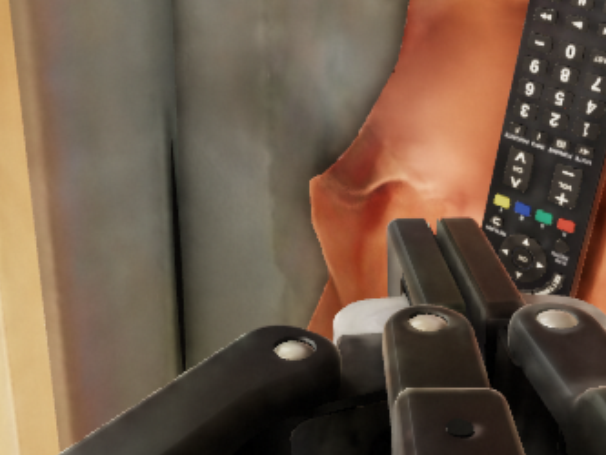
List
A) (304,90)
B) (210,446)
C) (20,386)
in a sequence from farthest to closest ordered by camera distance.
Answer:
(304,90), (20,386), (210,446)

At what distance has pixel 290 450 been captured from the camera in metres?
0.118

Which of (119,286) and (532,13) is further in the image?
(119,286)

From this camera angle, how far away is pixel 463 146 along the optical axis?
18.81 inches

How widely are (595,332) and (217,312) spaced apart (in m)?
0.534

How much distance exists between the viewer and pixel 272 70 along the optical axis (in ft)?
1.795

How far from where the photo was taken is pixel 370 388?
12.0 centimetres

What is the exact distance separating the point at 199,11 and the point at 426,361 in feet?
1.571

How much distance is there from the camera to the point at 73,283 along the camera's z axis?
0.562 meters

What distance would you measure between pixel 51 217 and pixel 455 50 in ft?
0.810

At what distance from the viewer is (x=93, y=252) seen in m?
0.570

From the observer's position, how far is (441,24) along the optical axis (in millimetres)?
459

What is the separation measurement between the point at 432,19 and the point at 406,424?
38.8cm

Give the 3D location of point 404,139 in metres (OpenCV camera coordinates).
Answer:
(0.054, -0.047, 0.496)

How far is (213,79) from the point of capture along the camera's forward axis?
57.6 cm

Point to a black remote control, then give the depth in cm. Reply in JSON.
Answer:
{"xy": [546, 166], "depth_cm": 42.9}

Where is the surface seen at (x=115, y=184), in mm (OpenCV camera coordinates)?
(-116, -26, 572)

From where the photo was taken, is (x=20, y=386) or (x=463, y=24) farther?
(x=463, y=24)
